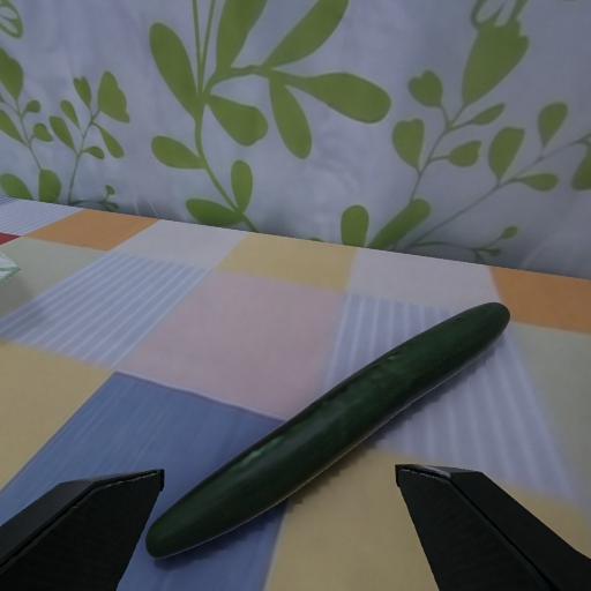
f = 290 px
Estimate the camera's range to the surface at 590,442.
0.167m
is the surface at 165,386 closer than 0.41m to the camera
Yes
